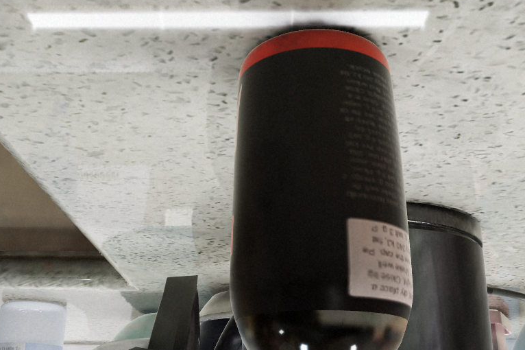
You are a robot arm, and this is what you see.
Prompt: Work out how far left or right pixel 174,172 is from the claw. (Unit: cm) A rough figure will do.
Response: left by 7 centimetres

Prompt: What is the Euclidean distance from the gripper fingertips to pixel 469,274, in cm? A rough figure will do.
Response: 21 centimetres

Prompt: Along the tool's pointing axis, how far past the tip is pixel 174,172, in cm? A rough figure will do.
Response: 15 centimetres

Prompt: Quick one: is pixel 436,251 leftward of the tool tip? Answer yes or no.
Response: no

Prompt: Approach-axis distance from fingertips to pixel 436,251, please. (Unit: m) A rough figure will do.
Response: 0.17 metres

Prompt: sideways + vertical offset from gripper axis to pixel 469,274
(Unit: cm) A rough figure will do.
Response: right by 9 centimetres and down by 7 centimetres

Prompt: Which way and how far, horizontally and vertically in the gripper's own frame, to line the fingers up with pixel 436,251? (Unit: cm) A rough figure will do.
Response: right by 7 centimetres and down by 6 centimetres

